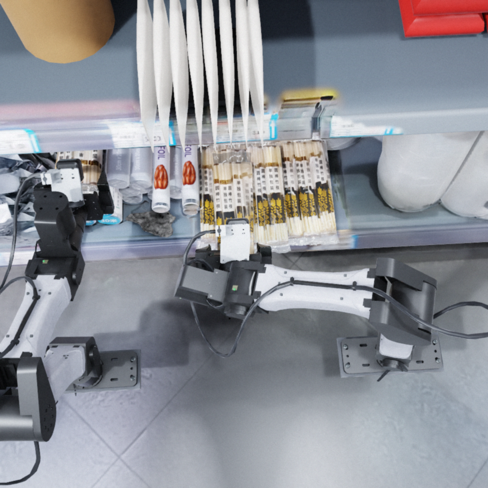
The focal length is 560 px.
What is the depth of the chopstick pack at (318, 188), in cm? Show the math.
Physical size ~ 7.1 cm
Edge pixels: (298, 190), (331, 187)
Apparent size = sqrt((331 - 298)**2 + (190 - 187)**2) = 33 px
Depth = focal length * physical size / apparent size = 560 * 7.1 / 33 = 120.5 cm
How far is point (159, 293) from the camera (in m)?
1.38
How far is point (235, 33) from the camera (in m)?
0.93
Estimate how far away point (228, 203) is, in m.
1.15
